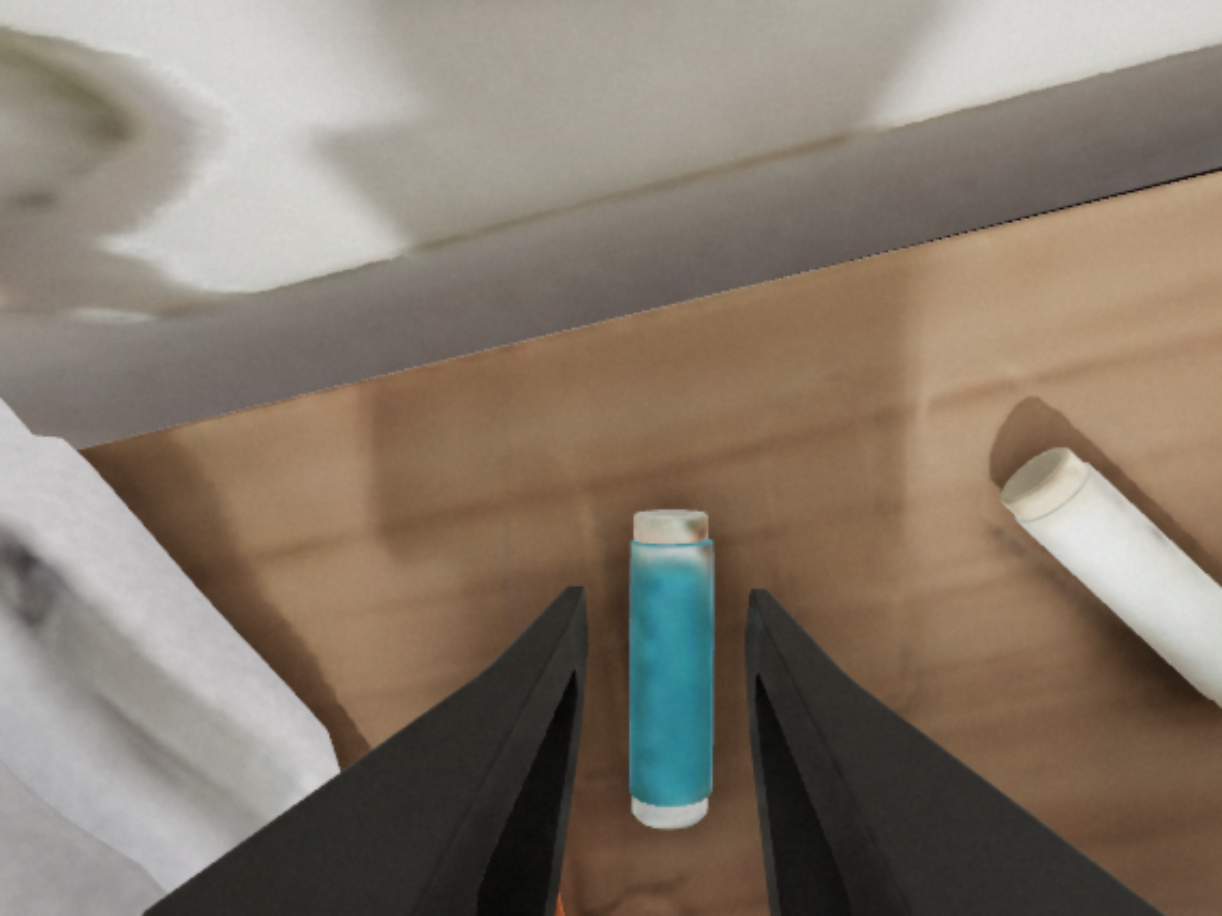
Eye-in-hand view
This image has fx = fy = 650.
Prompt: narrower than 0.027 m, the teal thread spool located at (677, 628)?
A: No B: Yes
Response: B

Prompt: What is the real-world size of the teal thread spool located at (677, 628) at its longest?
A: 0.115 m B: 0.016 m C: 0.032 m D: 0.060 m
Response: D

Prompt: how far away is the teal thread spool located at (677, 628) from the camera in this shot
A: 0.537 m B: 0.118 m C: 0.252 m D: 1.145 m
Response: B

